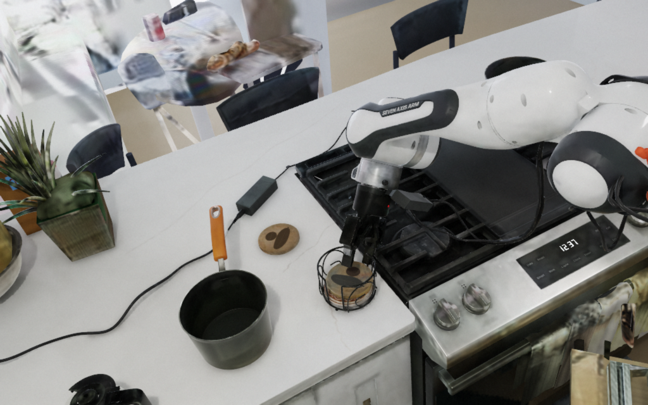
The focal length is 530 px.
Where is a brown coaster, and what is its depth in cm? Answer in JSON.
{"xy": [271, 236], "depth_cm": 128.6}
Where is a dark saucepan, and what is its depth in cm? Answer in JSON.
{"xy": [217, 326], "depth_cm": 110.8}
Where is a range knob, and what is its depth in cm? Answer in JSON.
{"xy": [450, 312], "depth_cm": 102.4}
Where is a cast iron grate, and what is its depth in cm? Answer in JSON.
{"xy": [471, 257], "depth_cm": 112.3}
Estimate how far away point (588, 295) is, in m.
1.283
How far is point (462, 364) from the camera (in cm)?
116.1
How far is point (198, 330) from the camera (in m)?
1.076
